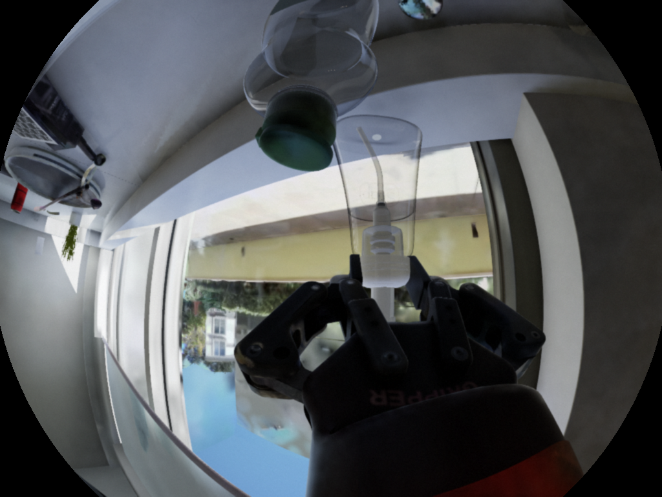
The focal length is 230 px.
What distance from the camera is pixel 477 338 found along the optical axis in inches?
4.11

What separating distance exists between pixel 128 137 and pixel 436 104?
54.8 centimetres

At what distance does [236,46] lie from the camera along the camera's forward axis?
195mm

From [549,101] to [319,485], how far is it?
0.287m

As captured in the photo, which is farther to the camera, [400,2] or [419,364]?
[400,2]

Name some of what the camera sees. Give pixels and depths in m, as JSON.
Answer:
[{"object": "long thin utensil", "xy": [96, 202], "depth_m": 0.355}, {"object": "planter", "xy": [75, 217], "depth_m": 0.670}, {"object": "round tray", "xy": [77, 172], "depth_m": 0.353}]

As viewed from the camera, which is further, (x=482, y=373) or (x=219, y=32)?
(x=219, y=32)

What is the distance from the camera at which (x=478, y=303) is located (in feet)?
0.344

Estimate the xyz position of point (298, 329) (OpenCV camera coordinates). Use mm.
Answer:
(-15, 37, 101)

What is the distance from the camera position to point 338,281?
0.439 feet

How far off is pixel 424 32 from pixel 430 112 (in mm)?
110

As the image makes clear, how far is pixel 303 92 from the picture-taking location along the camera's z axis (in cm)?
7.2

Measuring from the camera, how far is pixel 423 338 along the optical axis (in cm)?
8.5

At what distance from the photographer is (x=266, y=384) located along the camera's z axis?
0.079 m

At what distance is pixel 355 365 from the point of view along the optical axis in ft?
0.241

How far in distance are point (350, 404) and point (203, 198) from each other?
1.501 feet

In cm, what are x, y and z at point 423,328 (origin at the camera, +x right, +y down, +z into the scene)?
(3.9, 3.4, 9.0)

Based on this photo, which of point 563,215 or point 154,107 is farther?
point 154,107
